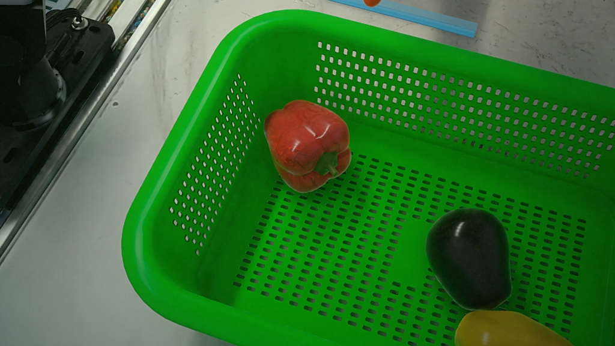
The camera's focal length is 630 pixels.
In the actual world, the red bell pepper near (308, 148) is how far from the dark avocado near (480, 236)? About 140 mm
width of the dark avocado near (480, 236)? About 57 mm
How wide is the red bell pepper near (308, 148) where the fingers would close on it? About 68 mm
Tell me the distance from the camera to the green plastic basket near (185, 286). About 439 mm
